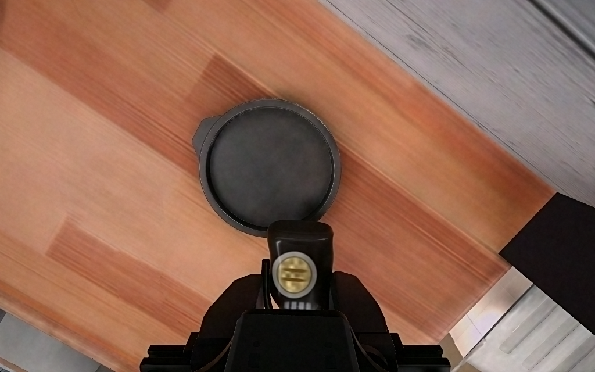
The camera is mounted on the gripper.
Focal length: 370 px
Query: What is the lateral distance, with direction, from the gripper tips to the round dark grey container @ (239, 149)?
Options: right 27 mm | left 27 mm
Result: left 27 mm
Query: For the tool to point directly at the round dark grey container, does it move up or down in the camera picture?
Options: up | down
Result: up
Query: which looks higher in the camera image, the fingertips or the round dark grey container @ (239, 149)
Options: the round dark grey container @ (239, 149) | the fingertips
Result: the round dark grey container @ (239, 149)
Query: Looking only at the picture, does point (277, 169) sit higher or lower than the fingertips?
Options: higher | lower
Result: higher
